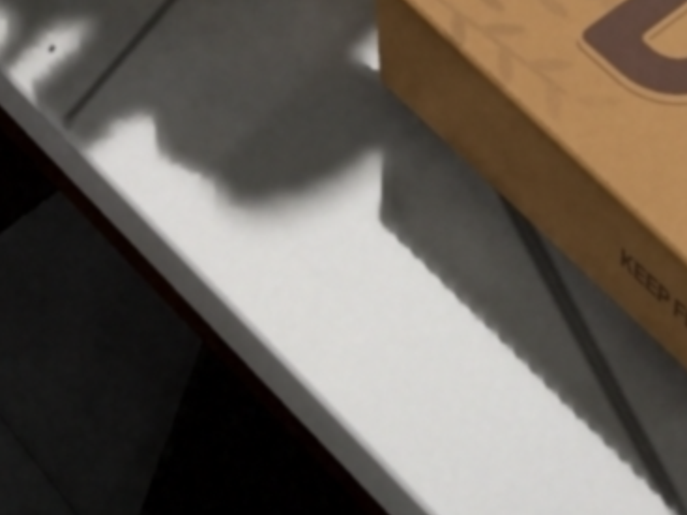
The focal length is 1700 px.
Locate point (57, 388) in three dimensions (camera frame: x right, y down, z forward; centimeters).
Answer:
(-20.0, 9.2, 120.1)

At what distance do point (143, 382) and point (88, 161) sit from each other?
781mm

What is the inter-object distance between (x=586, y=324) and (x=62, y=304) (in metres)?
0.891

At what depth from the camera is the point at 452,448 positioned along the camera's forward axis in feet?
1.225

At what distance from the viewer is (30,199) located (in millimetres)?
1365

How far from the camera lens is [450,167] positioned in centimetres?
41.2

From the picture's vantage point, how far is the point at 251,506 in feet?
3.946

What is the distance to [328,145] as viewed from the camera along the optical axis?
1.379ft

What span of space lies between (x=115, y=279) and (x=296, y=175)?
842mm

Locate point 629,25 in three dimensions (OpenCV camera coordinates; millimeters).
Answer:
(62, -50, 364)

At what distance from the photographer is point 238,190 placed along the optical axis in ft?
1.366

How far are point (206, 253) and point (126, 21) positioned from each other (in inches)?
3.05

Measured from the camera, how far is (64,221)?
4.187 ft

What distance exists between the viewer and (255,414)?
1240mm

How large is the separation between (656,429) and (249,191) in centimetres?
11.5

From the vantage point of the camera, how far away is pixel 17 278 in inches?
49.37

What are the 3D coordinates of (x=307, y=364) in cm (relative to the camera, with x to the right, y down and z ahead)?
(-0.8, 2.4, 38.9)
